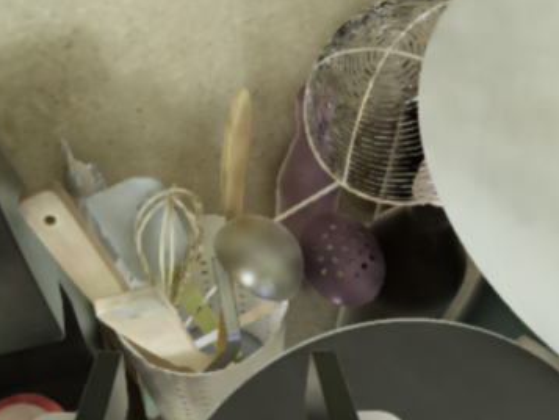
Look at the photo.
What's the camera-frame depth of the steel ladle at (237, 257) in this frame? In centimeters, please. Roughly 29.4 centimeters
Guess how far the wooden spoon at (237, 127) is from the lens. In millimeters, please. Roughly 318 millimeters
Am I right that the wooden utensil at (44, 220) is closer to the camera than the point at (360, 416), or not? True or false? False
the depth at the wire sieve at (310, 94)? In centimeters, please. Roughly 34.8 centimeters
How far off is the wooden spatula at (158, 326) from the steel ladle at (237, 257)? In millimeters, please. Roughly 65 millimeters
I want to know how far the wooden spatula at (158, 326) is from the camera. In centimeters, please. Roughly 24.6 centimeters
